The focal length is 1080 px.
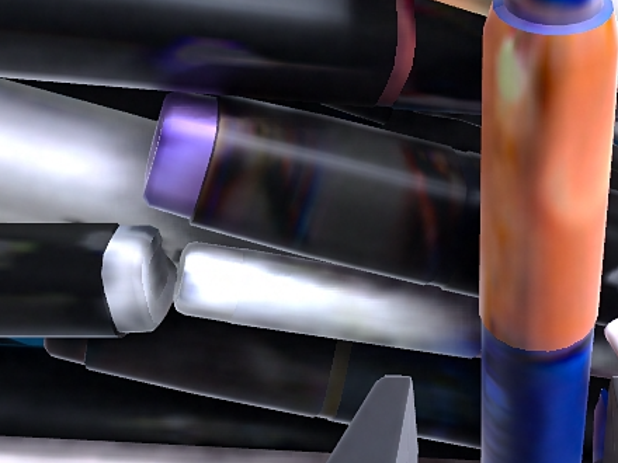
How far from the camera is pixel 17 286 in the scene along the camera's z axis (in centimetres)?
12.7

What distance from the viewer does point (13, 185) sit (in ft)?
0.41

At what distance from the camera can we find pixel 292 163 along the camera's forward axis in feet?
0.38

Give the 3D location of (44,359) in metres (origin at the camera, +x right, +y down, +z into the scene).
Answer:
(-0.037, 0.018, 0.164)

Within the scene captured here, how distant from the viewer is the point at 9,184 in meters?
0.12

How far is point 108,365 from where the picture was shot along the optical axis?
0.456 feet

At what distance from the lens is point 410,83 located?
0.12 metres

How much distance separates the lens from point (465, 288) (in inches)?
4.87

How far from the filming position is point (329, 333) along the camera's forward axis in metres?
0.13

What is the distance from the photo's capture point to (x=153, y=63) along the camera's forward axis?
112 mm
